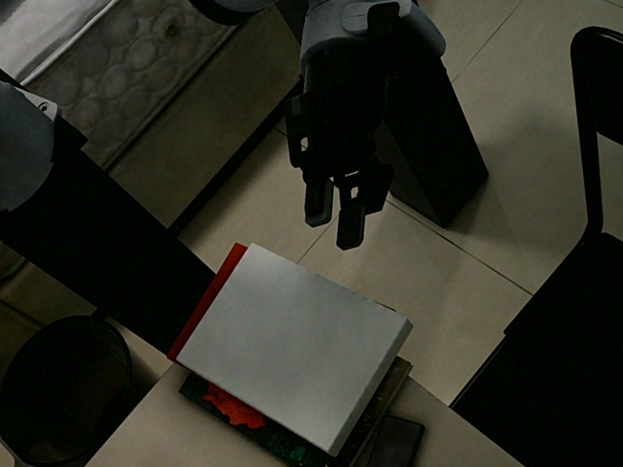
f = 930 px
The scene depth at the white book seen at column 276, row 335 is 920 mm.
Given the dark rectangular slab seen at column 396, row 453 and the point at column 132, row 11, the farther one from the lens is the point at column 132, row 11.
The distance of the dark rectangular slab seen at column 396, row 453 from the white book seen at column 276, row 335 is about 161 mm.
